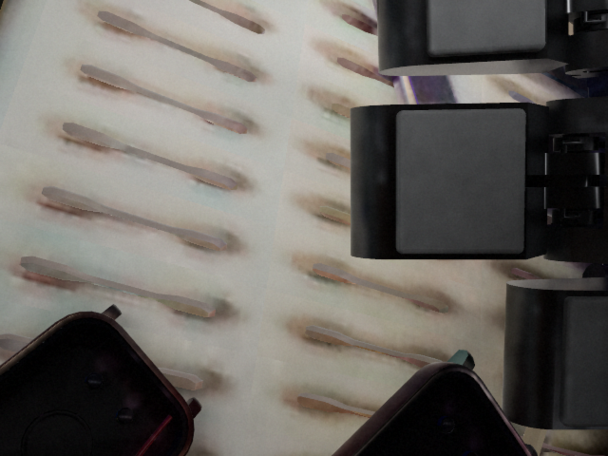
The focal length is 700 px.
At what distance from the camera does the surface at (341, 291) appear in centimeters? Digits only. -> 18.1
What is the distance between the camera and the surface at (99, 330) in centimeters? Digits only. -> 14.2
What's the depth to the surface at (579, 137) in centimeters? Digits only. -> 13.4
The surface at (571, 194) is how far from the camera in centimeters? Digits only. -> 13.4
